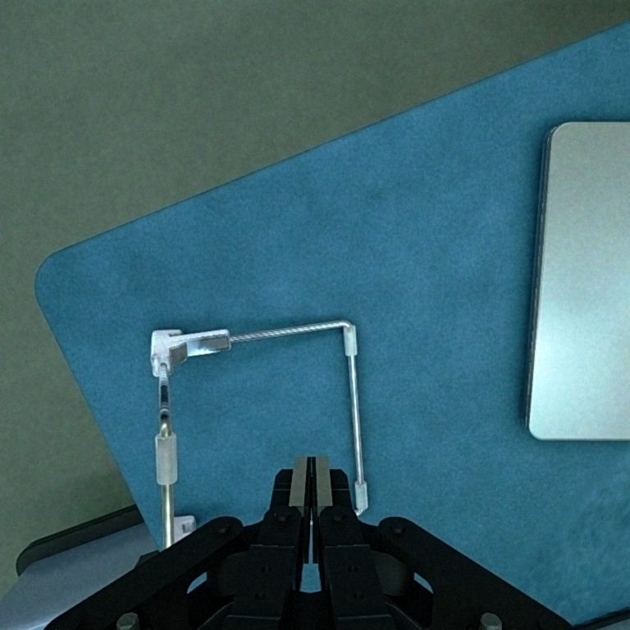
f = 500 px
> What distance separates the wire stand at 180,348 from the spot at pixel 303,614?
Somewhere around 8.5 inches.
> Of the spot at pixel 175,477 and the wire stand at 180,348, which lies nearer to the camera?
The spot at pixel 175,477, by the look of it.
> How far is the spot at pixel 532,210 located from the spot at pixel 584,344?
About 3.9 inches apart.
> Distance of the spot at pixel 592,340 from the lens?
It's about 13.4 inches away.
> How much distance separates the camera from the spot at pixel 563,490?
The camera is 14.9 inches from the spot at pixel 563,490.
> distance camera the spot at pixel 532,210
13.5 inches from the camera.
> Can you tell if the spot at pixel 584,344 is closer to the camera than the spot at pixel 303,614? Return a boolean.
false
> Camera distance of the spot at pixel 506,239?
I'd say 13.6 inches.
